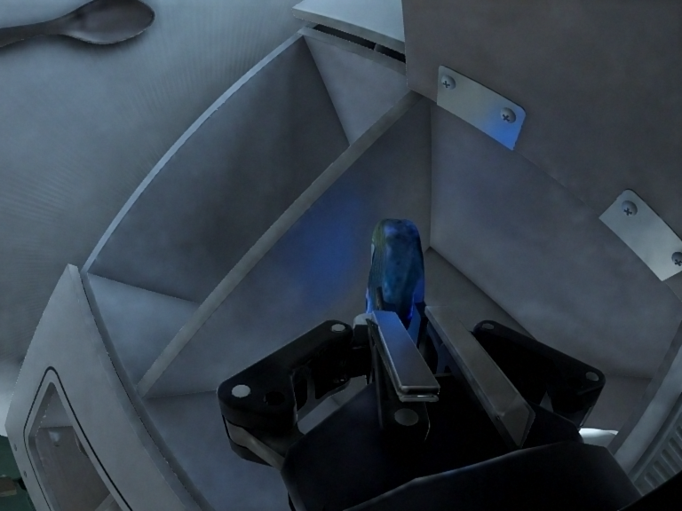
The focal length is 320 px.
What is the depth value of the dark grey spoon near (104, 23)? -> 13.4 cm
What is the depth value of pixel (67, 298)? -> 16.7 cm
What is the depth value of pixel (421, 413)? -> 6.9 cm
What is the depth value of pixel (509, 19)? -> 7.7 cm
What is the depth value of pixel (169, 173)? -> 19.5 cm
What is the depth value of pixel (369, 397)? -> 8.3 cm
